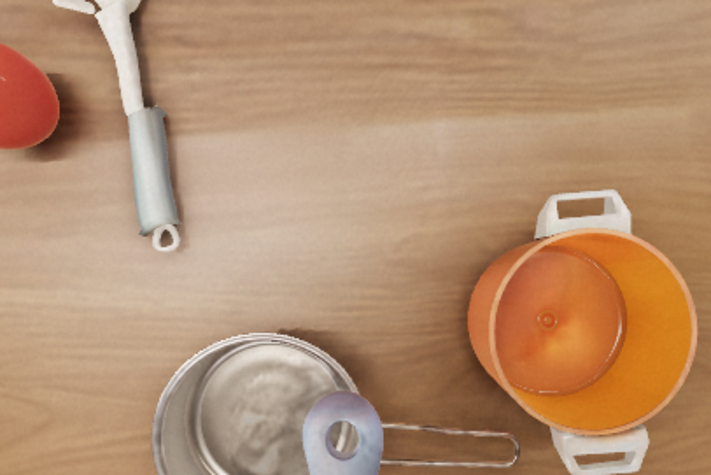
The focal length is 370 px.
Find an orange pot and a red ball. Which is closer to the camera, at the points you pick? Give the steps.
Orange pot: pixel (554, 300), depth ≈ 18.5 cm
Red ball: pixel (11, 93), depth ≈ 15.5 cm
Comparison: 15.5 < 18.5
Answer: red ball
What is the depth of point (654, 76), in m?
0.189
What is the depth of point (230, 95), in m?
0.189
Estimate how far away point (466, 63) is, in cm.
18.9
